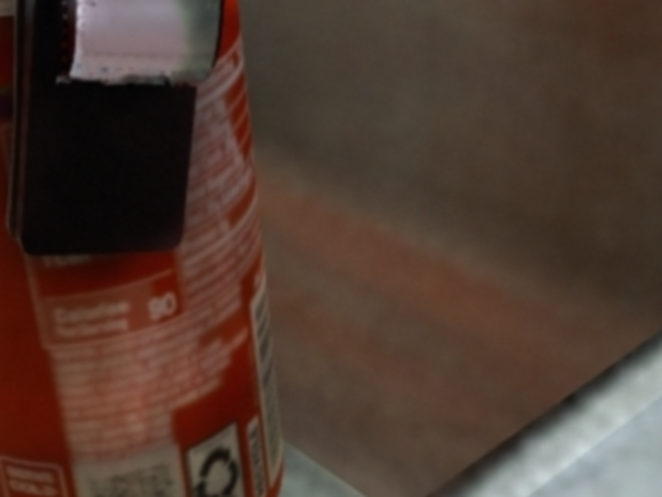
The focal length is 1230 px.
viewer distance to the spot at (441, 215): 263 millimeters
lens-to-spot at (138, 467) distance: 184 millimeters
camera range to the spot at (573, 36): 221 millimeters
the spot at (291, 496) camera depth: 249 millimeters
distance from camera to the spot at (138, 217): 157 millimeters
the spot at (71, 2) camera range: 132 millimeters
